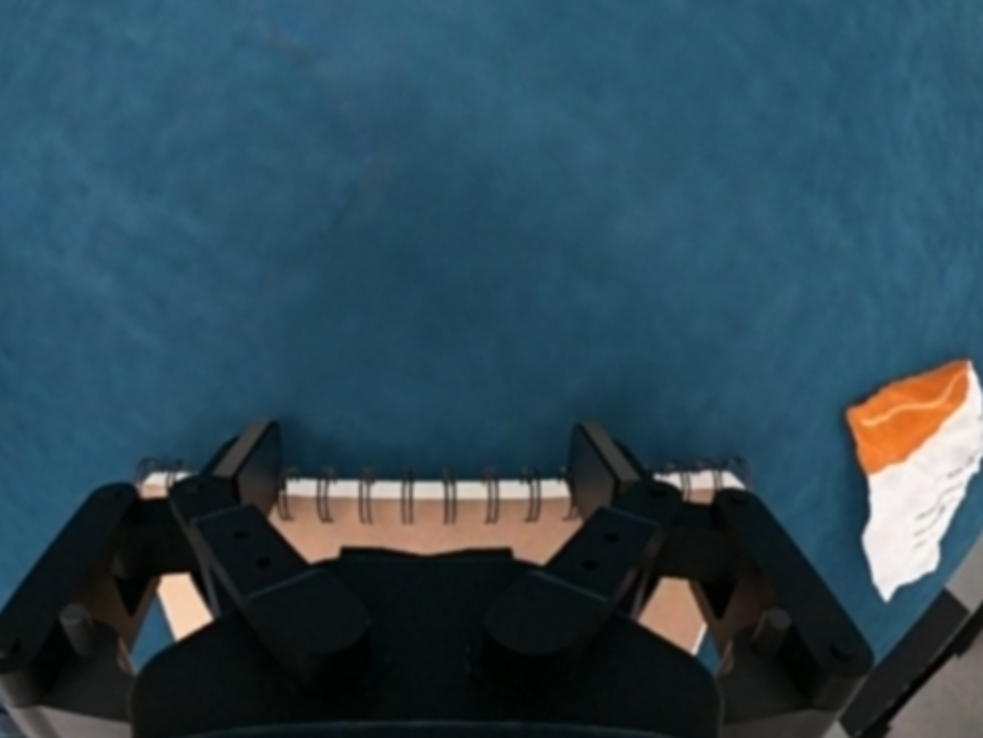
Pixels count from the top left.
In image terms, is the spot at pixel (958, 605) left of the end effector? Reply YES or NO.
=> NO
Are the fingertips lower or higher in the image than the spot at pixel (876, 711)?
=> higher
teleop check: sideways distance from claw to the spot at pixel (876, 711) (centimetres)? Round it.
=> right by 35 cm
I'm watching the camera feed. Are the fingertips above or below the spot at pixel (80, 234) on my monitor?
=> below
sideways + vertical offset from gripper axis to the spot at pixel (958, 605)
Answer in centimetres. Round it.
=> right by 41 cm, down by 17 cm
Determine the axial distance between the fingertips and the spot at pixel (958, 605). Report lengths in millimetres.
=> roughly 17 mm
